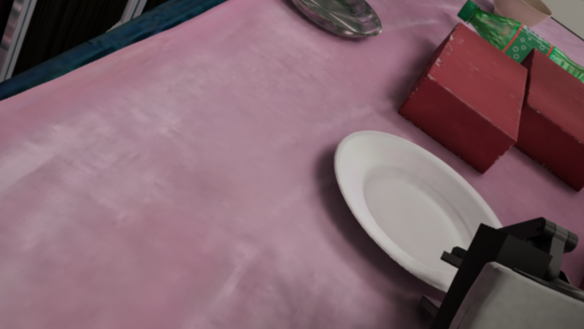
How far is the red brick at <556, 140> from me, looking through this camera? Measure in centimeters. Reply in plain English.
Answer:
It's about 75.9 centimetres away.
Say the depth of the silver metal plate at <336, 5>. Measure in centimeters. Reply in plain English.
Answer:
The silver metal plate at <336, 5> sits about 81.7 centimetres away.
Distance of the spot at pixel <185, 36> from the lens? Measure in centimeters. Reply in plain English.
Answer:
It's 57.8 centimetres away.
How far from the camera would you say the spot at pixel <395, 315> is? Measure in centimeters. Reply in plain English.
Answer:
44.9 centimetres or so.
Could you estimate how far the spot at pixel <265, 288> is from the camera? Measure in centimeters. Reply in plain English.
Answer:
Estimated at 40.6 centimetres.
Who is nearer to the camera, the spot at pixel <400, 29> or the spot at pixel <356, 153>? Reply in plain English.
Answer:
The nearer one is the spot at pixel <356, 153>.
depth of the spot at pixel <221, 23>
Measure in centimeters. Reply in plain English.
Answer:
Roughly 63.0 centimetres.
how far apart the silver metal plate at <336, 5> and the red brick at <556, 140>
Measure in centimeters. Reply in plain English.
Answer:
My estimate is 31.0 centimetres.
